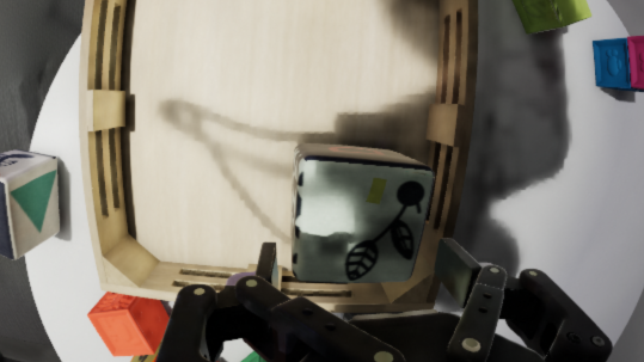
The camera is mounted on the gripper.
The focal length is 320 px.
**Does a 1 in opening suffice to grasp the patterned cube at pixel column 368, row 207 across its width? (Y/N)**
N

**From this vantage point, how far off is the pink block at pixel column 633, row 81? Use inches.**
6.7 in

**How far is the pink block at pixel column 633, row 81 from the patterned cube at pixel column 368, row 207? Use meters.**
0.325 m

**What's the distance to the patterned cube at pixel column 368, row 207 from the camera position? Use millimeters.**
177 mm

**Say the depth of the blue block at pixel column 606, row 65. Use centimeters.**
20.3 cm

